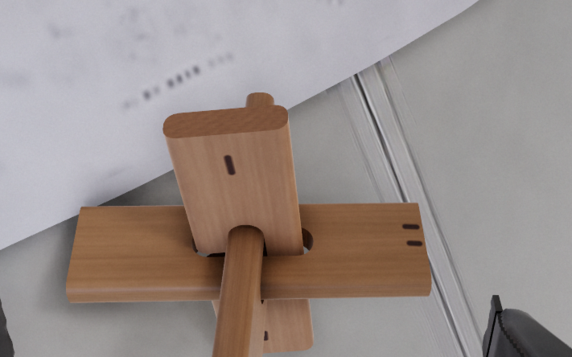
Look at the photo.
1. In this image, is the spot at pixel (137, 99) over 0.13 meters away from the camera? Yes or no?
yes
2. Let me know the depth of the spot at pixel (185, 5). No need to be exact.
That's 0.21 meters.
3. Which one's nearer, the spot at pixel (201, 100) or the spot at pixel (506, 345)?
The closer one is the spot at pixel (506, 345).
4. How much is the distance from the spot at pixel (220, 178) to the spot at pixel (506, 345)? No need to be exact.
Best guess: 0.09 meters.
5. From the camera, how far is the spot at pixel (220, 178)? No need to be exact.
Looks like 0.17 meters.
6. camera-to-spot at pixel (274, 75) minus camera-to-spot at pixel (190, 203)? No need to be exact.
The gap is 0.06 meters.
